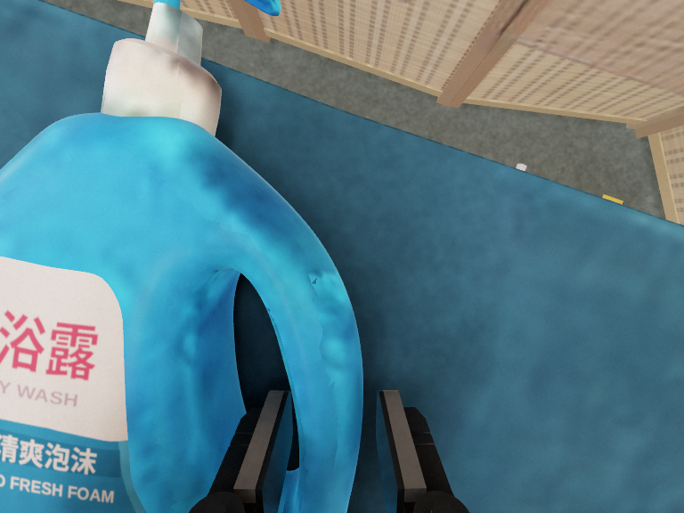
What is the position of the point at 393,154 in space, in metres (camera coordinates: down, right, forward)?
(-0.043, 0.022, 0.137)

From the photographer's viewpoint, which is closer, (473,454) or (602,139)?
(473,454)

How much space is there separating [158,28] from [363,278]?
11.0 cm

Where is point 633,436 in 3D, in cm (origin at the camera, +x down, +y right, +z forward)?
(8.2, 13.3, 14.8)

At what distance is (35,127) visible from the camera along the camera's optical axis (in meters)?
0.137

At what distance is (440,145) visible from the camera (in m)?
0.137

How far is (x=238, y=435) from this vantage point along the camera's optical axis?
0.094 metres

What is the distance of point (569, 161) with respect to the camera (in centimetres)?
84.1

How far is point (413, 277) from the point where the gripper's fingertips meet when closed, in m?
0.068

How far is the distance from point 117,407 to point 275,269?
2.07 inches

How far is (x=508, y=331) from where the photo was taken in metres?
0.144

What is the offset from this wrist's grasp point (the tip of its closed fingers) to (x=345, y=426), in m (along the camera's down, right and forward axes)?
(-0.005, 0.004, -0.010)

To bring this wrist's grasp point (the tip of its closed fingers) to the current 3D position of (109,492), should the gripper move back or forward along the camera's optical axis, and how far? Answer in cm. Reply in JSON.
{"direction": "back", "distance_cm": 2.3}

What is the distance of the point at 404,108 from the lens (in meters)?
0.831

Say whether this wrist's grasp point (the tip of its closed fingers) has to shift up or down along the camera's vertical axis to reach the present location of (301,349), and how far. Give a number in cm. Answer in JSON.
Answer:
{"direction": "up", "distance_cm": 3.0}

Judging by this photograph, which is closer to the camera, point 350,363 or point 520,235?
point 350,363

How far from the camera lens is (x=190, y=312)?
0.092 meters

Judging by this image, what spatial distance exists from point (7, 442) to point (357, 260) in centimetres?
11.8

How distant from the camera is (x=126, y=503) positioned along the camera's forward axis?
84mm

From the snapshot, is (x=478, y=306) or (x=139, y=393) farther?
(x=478, y=306)

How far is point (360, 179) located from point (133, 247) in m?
0.088

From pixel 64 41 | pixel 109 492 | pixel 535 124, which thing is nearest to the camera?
pixel 109 492

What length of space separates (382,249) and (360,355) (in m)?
0.051

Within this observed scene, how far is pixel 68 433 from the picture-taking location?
0.270 ft

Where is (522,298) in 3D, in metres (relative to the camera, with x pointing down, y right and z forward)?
(0.019, 0.079, 0.142)

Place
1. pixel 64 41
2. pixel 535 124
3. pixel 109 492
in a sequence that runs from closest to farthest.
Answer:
pixel 109 492, pixel 64 41, pixel 535 124

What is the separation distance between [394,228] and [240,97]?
0.279 feet
